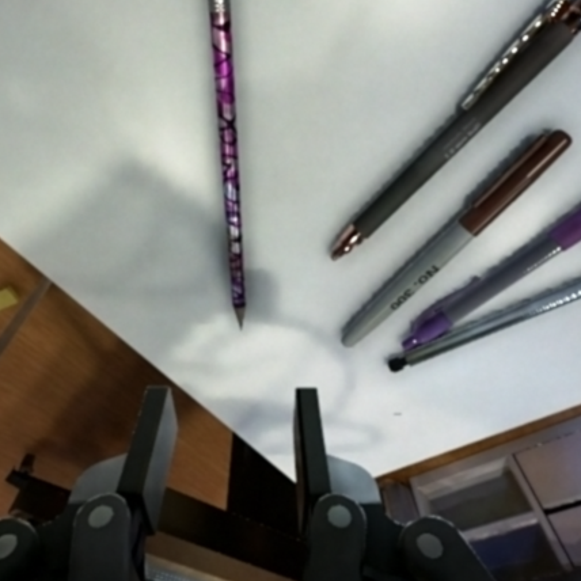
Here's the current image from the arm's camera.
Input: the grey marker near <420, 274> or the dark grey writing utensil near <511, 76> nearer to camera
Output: dark grey writing utensil
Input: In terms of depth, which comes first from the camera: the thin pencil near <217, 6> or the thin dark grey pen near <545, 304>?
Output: thin pencil
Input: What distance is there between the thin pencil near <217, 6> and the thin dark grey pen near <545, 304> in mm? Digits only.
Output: 208
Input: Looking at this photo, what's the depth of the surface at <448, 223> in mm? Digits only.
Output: 212
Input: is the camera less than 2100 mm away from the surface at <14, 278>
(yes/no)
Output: Yes.
